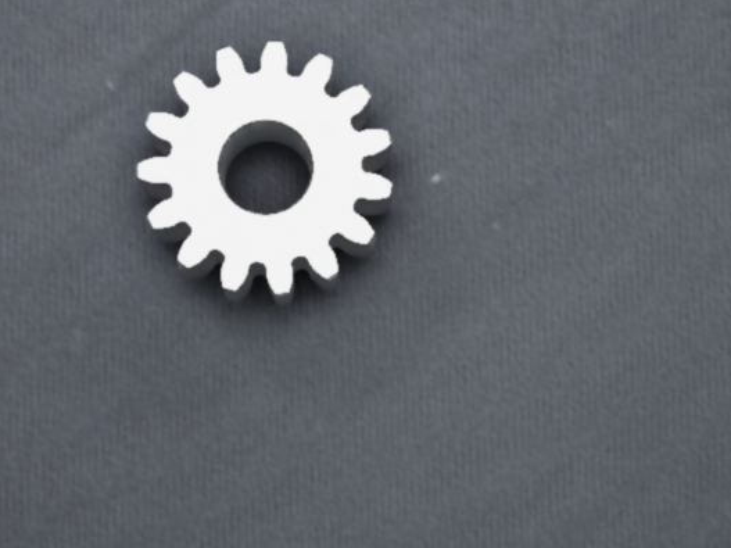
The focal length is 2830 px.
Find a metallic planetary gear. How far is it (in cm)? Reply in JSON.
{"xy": [194, 215], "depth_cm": 46.1}
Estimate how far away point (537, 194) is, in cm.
48.8
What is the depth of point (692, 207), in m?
0.489
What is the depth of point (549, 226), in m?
0.488
